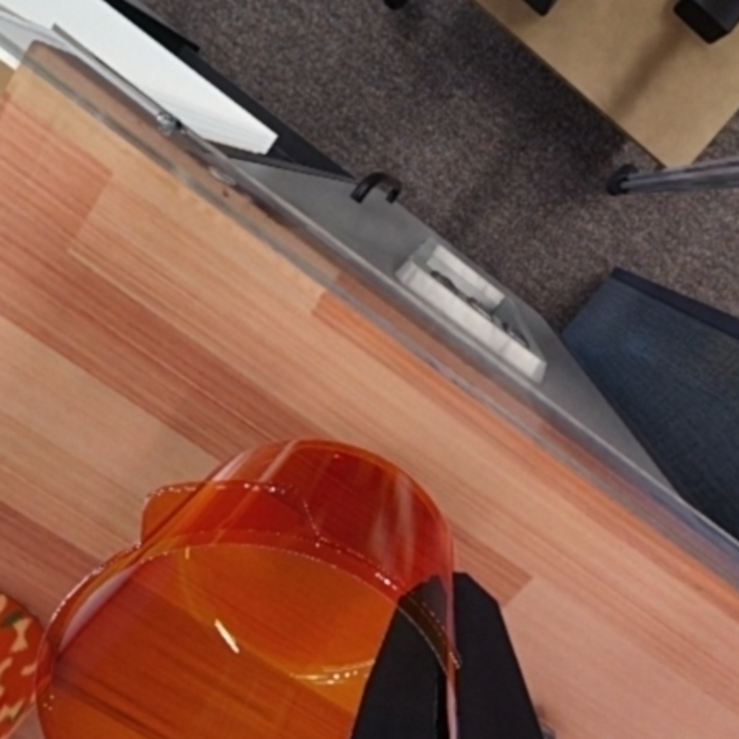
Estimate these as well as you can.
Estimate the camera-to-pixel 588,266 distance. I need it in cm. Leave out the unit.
56.3

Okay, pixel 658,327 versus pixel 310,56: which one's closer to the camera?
pixel 658,327

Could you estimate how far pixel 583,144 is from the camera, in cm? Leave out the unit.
48.9

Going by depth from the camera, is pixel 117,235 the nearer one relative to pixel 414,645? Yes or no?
No.

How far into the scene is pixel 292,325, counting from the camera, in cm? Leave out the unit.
13.2

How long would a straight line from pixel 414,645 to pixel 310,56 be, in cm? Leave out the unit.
68.9

